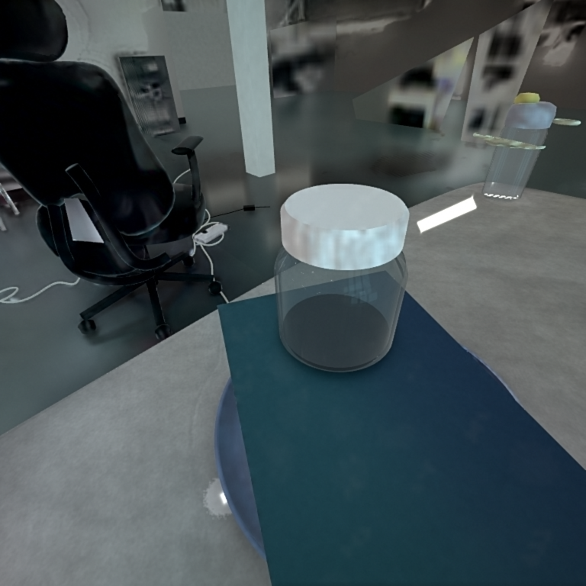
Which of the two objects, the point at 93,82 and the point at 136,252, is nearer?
the point at 93,82

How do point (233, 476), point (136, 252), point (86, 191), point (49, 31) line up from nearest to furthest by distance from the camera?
point (233, 476) < point (49, 31) < point (86, 191) < point (136, 252)

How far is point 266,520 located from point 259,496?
1.0 centimetres

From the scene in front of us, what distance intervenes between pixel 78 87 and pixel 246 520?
1.162 metres

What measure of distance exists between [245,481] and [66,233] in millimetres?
1315

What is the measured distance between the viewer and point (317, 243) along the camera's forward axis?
5.97 inches

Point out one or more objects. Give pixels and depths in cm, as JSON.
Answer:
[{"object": "clear water bottle", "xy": [519, 156], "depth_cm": 62.4}, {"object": "black office chair", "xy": [85, 128], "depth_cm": 96.3}]

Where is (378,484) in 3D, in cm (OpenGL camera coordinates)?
(4.0, -8.9, -15.0)

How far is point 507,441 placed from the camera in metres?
0.164

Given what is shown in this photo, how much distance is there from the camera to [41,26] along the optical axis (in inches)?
31.52

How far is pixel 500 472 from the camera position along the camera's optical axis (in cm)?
15.2

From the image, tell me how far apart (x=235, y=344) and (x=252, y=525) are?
4.64 inches

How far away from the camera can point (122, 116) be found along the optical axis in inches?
37.53

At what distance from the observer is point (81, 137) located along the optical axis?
0.975 meters

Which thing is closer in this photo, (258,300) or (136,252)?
(258,300)

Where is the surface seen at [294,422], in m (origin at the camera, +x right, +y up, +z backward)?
(0.001, -0.071, -0.176)

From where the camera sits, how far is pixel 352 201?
17.4cm

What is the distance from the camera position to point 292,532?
136 mm
